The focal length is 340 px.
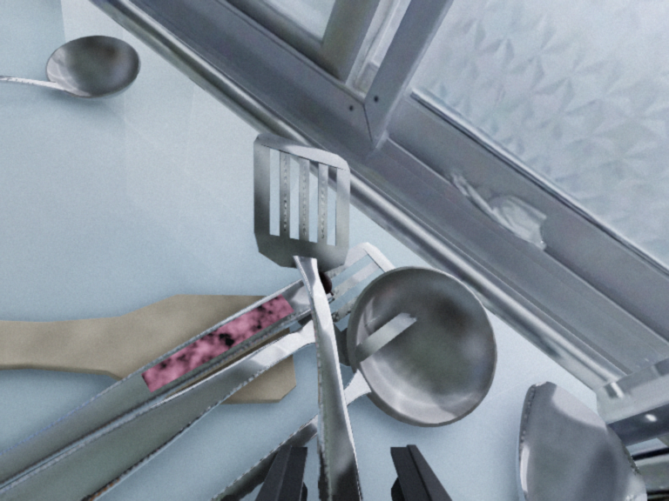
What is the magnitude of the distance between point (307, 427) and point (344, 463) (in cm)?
2.8

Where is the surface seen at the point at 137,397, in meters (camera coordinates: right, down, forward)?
(-0.094, 0.070, 0.162)

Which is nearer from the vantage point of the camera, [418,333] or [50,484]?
[50,484]

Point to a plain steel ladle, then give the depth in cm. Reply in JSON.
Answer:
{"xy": [93, 61], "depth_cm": 32.8}

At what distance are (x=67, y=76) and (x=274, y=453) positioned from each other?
1.216 feet

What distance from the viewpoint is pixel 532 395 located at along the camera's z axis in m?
0.257

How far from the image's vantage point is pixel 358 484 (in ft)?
0.505

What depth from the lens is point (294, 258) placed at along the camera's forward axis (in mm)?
220

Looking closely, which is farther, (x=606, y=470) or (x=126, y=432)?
(x=606, y=470)

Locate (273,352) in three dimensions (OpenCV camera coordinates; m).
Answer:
(-0.034, 0.057, 0.190)

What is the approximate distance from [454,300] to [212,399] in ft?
0.589

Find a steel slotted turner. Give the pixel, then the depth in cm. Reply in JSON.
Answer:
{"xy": [341, 477], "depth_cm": 15.1}

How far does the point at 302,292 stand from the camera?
0.765 ft

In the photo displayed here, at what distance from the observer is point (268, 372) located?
0.667 feet

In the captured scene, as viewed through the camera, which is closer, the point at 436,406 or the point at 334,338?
the point at 334,338

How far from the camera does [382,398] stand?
0.224 meters

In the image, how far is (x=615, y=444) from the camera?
25.5 centimetres

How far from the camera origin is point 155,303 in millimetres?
204

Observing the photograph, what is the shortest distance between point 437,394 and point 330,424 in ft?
0.354
